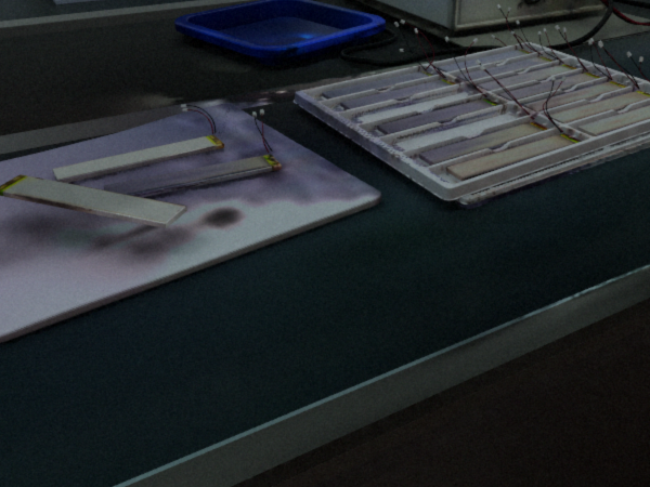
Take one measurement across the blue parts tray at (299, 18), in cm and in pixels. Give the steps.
Physical size ≈ 23.3 cm
Opposite edges: (205, 44), (370, 14)
Size in pixels = √((370 − 205)² + (44 − 14)²) = 168 px
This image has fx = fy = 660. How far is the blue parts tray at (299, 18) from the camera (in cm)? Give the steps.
Distance = focal length × physical size / size in pixels = 660 × 23.3 / 168 = 91.5 cm
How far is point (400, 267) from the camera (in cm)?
41.3
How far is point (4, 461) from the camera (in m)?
0.284
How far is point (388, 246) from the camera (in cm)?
43.4
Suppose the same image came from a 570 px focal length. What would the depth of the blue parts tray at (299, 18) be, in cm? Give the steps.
Distance = focal length × physical size / size in pixels = 570 × 23.3 / 168 = 79.1 cm
